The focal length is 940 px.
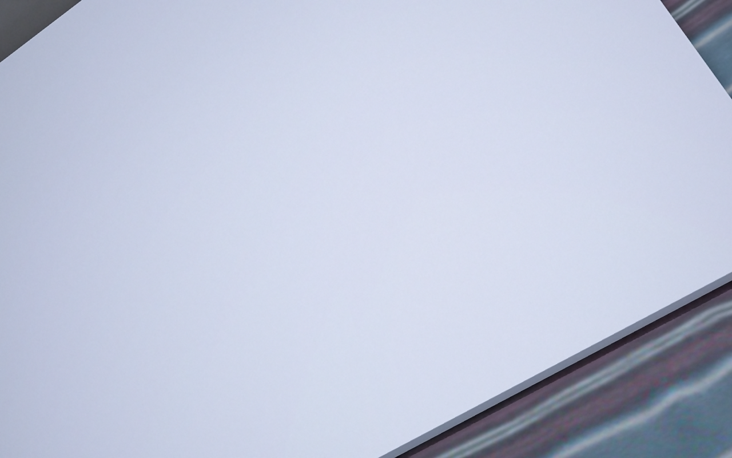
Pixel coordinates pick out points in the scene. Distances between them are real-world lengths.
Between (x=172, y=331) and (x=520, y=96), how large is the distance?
232 mm

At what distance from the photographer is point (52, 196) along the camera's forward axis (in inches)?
25.06

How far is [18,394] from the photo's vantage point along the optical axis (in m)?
0.577

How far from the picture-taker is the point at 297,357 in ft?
1.585

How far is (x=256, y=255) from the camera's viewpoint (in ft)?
1.720

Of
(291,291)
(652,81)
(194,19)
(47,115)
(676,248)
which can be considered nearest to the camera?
(676,248)

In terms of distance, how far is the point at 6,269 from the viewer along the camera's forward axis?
631 millimetres

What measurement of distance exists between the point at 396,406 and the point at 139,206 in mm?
234

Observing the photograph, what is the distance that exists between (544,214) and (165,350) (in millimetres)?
228

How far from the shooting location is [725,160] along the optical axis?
410 millimetres

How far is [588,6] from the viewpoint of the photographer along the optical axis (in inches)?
18.83

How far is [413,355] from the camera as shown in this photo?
17.70 inches

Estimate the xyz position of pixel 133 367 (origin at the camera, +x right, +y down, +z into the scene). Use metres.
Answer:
(-0.132, 0.079, 0.538)

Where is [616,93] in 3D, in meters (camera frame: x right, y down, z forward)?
(0.120, -0.065, 0.450)

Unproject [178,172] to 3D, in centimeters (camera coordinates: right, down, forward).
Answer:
(-11.6, -3.5, 58.3)

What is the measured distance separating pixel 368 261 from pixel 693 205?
0.162 meters

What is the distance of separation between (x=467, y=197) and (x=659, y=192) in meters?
0.094

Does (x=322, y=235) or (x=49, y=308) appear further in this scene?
(x=49, y=308)

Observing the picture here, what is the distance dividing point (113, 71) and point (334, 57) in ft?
0.619

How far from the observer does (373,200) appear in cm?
49.8

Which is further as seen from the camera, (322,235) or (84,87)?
(84,87)

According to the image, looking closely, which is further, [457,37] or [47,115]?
[47,115]

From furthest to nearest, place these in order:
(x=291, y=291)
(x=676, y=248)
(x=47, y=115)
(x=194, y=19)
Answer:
(x=47, y=115)
(x=194, y=19)
(x=291, y=291)
(x=676, y=248)
